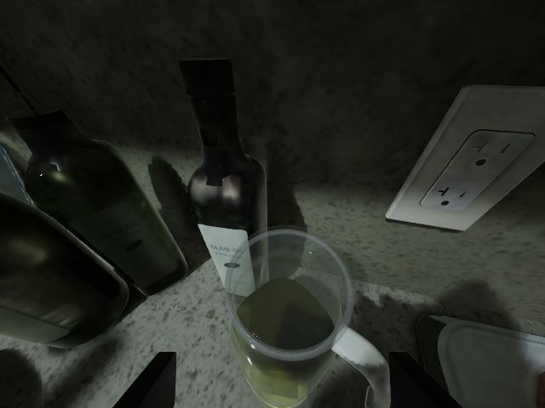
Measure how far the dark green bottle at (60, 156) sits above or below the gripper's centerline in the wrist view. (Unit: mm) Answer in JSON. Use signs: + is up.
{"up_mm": 112}
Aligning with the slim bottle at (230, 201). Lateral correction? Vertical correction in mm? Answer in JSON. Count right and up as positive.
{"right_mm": -32, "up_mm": 76}
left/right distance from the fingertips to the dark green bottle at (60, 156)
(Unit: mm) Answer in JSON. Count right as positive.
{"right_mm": -171}
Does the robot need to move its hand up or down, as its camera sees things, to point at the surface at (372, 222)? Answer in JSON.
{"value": "up"}
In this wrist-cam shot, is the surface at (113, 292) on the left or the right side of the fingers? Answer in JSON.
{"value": "left"}
